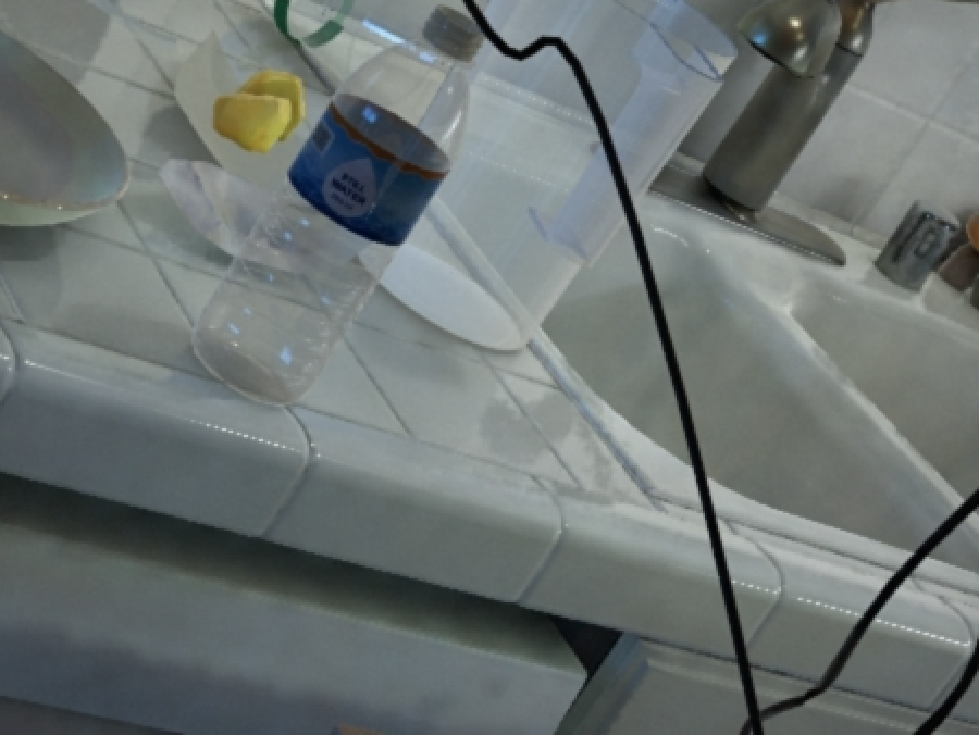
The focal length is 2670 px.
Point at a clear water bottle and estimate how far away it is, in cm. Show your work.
Pixel: (327, 188)
Edges: (229, 387), (465, 17)
Span in the image = √((465 - 229)² + (387 - 17)²) = 439 px
Actual span ≈ 19.9 cm
Depth = focal length × actual span / span in the image = 2670 × 19.9 / 439 = 121.0 cm
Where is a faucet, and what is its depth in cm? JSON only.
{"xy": [753, 146], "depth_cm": 198.6}
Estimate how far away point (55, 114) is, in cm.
134.1
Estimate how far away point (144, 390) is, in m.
1.16
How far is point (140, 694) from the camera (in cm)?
124.5
